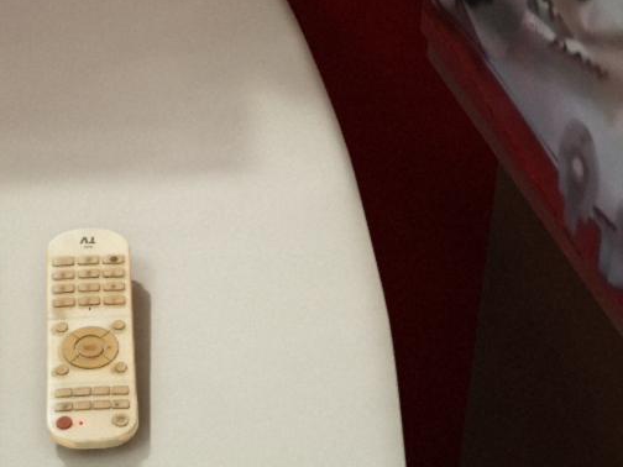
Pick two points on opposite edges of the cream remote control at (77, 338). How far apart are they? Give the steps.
Real span ≈ 4.3 cm
Edges: (47, 338), (133, 338)
Span in pixels = 133 - 47 = 86 px
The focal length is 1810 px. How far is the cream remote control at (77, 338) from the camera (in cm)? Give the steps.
Depth = focal length · real span / span in pixels = 1810 · 4.3 / 86 = 90.5 cm
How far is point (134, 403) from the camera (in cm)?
88.2
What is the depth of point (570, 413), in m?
1.434
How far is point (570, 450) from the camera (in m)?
1.448
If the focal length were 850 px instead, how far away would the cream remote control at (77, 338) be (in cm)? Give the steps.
Depth = focal length · real span / span in pixels = 850 · 4.3 / 86 = 42.5 cm
